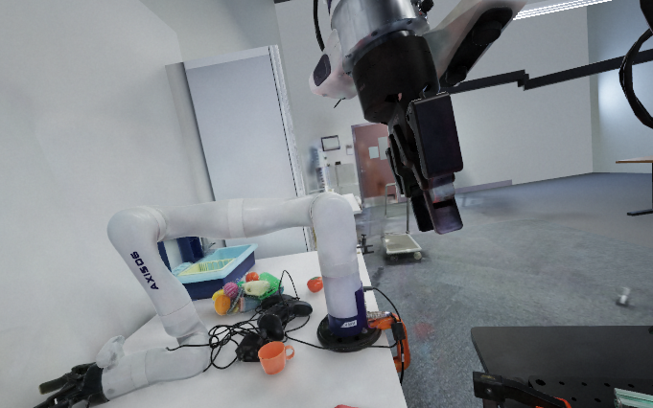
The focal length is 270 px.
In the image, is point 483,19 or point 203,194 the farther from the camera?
point 203,194

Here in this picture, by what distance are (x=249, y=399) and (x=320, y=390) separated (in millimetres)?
136

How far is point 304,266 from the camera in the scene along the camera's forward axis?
1.209 metres

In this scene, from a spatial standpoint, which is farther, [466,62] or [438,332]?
[438,332]

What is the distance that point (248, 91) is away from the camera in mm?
1375

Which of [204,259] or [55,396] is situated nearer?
[55,396]

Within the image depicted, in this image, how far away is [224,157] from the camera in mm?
1435

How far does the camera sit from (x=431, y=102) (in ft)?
0.643

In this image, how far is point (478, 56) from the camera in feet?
0.889

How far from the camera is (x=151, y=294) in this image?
575mm

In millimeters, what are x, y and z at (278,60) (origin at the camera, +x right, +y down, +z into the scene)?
(-239, -706, 1349)

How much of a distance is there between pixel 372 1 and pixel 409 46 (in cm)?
4.9

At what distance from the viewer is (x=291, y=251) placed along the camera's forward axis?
151.8cm

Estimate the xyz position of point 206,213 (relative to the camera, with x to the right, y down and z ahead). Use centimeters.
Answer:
(-26.3, 2.0, 59.3)

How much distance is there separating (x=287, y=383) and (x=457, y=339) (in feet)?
4.921

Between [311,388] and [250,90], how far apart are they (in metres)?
1.308

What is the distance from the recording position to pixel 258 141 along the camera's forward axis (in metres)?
1.417
